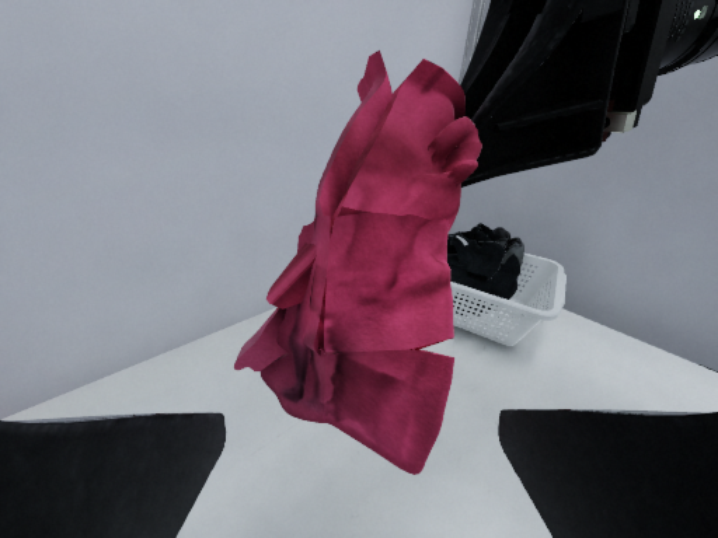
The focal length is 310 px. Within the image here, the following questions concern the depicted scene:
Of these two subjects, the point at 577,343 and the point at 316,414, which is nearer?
the point at 316,414

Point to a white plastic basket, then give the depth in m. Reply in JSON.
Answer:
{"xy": [533, 311], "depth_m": 0.505}

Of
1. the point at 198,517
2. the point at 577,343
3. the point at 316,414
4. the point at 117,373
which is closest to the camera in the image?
the point at 316,414

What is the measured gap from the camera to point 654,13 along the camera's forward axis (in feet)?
0.438

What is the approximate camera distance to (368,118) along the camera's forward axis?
0.154m

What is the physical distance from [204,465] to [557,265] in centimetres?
75.3

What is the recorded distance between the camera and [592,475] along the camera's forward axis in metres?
0.064

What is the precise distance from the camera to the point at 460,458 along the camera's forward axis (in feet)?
1.291

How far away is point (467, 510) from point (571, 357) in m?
0.375

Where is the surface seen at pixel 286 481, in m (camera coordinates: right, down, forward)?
(-0.084, 0.248, 0.358)

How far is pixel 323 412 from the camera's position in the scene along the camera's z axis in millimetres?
172

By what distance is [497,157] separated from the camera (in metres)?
0.163

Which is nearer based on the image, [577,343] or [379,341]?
[379,341]

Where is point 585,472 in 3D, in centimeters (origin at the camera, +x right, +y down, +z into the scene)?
(4.9, 4.4, 6.6)

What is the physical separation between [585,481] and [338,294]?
0.345ft

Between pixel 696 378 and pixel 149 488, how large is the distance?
81.6 cm

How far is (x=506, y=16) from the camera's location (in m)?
0.157

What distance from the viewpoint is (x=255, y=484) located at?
0.353m
